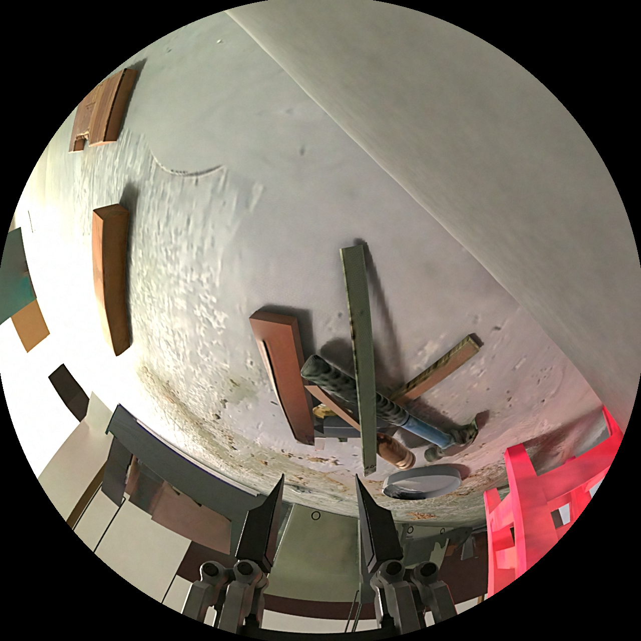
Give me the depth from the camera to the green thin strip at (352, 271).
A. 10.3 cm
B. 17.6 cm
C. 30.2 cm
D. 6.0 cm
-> B
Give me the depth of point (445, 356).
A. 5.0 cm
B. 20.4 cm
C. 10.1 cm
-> B
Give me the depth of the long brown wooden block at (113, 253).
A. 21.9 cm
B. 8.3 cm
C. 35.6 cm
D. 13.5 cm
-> A
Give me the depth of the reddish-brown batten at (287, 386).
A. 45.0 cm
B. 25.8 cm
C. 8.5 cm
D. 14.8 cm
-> B
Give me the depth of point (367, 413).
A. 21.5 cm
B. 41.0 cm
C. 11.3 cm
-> A
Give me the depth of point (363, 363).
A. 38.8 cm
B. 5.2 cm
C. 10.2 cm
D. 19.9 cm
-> D
